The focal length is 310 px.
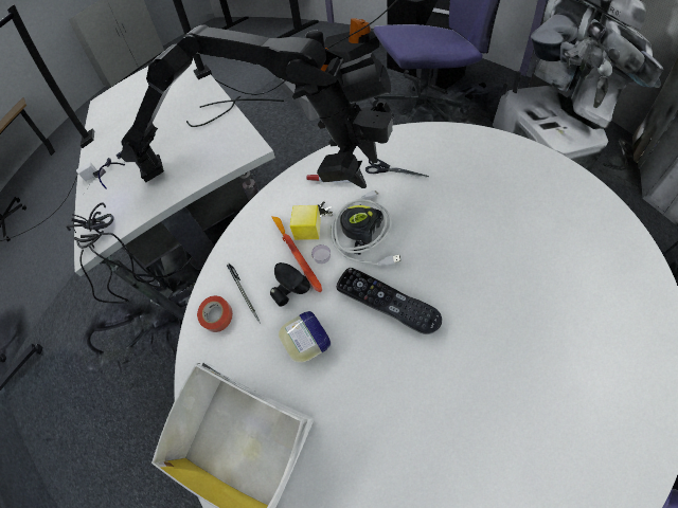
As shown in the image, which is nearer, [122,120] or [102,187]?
[102,187]

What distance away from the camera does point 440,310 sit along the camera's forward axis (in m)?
0.515

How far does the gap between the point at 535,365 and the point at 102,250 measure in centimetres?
95.9

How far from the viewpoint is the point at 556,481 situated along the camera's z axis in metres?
0.332

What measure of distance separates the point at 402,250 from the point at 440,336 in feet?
0.583

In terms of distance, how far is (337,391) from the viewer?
461 millimetres

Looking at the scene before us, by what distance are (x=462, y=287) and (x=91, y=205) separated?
0.976 m

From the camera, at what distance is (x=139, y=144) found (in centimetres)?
57.6

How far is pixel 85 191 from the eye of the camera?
0.734 metres

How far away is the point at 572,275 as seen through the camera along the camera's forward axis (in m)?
0.518

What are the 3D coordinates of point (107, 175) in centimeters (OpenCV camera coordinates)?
(-71.6, -24.4, 75.5)

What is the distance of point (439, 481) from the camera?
0.371m

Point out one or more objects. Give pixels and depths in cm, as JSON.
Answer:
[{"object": "white cable coil", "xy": [393, 259], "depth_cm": 54.8}, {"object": "purple chair", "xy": [444, 48], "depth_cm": 133.4}, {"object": "white box", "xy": [244, 463], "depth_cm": 40.3}, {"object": "yellow block", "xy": [306, 221], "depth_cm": 57.1}, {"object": "rounded container", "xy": [299, 331], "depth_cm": 47.0}, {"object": "red tape roll", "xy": [204, 309], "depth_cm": 53.0}]

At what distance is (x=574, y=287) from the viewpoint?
0.505 m

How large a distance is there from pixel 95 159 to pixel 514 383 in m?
1.321

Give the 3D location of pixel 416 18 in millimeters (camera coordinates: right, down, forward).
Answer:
(552, -1671, 1714)

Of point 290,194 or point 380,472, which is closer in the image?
point 380,472

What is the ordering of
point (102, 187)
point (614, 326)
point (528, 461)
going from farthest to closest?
point (102, 187)
point (614, 326)
point (528, 461)
